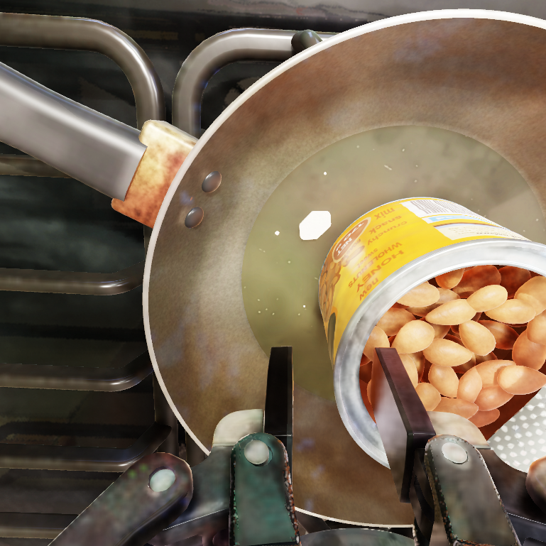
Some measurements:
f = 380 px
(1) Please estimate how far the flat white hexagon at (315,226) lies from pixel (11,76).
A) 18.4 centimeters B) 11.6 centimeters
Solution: B
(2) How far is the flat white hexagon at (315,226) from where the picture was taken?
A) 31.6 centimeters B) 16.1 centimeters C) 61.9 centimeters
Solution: B
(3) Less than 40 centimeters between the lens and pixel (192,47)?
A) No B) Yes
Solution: B
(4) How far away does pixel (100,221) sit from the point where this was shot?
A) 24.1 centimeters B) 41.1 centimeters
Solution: A
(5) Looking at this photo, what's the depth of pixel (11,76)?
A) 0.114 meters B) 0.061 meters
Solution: A
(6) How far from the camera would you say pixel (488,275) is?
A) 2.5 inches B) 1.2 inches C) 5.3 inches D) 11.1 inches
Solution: C
